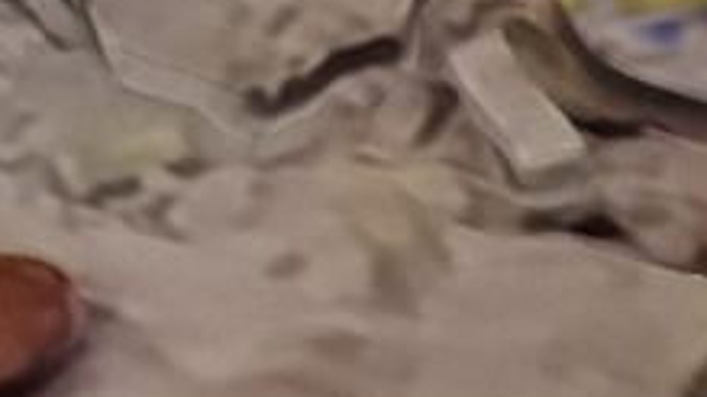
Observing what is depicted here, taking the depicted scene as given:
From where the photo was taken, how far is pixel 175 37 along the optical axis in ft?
0.928

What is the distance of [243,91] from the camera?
270 mm

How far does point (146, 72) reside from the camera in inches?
11.25

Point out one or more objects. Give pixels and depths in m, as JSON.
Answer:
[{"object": "white yellow blue fragment", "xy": [637, 17], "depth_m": 0.262}]

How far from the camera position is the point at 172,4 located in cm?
28.8

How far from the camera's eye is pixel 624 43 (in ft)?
0.847

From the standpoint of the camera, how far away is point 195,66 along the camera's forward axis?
277 millimetres

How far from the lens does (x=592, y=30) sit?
10.27 inches

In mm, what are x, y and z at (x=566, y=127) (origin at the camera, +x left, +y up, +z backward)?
(-37, 13, -241)

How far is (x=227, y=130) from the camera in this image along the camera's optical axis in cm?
28.1
